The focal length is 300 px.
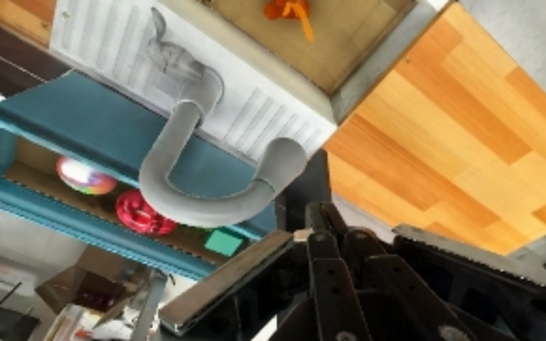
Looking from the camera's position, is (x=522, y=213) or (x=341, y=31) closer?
(x=341, y=31)

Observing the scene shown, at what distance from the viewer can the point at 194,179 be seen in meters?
0.28

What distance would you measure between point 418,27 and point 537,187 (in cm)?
29.2

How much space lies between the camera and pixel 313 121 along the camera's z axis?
38.4 centimetres

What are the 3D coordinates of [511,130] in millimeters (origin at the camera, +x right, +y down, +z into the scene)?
(292, -46, 381)

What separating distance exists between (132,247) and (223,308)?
0.24m

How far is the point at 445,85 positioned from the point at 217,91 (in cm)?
25.6

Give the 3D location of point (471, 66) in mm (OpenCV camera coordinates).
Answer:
(213, -109, 339)

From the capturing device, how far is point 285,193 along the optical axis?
0.43 m

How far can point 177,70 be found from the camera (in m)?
0.31

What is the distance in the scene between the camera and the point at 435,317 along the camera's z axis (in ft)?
0.25

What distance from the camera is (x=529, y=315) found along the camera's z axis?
81 millimetres

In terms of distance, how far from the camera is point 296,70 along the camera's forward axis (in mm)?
466

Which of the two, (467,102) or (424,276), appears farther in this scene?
(467,102)

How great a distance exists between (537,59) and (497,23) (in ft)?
0.57

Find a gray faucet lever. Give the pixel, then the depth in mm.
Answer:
(159, 51), 303 mm

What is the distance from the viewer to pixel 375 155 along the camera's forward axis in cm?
40.9

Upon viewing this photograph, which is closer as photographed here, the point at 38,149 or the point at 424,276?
the point at 424,276
